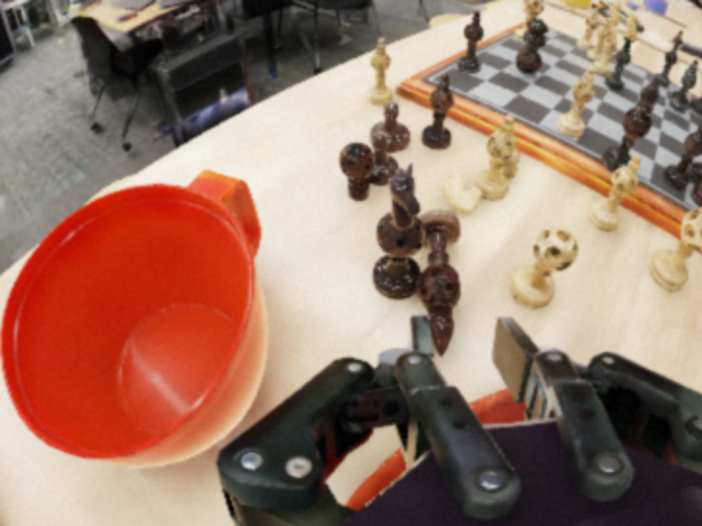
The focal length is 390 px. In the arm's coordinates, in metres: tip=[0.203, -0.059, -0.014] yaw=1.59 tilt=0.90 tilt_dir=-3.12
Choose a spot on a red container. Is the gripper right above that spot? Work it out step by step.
Red container: pixel (176, 349)
Where the gripper would land: (442, 376)
Error right in the picture ≈ -0.155 m
Error up in the picture ≈ 0.000 m
Picture right, in the arm's axes = (cos(yaw), sin(yaw)) = (cos(1.59), sin(1.59)) = (-0.019, 1.000)
Picture up, in the arm's axes = (-sin(yaw), cos(yaw)) = (-1.000, -0.019)
Move = error right × picture right + error up × picture up = -0.155 × (-0.019, 1.000) + 0.000 × (-1.000, -0.019) = (0.003, -0.155) m
Target = tip + move = (0.203, -0.059) + (0.003, -0.155) = (0.206, -0.214) m
Length of the move = √(0.003² + (-0.155)²) = 0.155 m
Lined up (within 0.02 m)? 0.155 ≥ 0.02, so no
